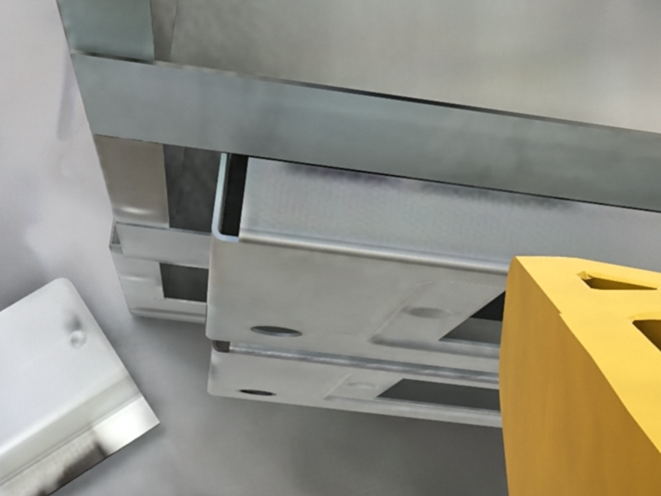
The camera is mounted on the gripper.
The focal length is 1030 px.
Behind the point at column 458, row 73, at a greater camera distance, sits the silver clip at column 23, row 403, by 14.6 cm.
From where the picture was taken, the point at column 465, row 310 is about 19.1 cm away.
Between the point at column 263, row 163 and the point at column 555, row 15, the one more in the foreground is the point at column 263, row 163.
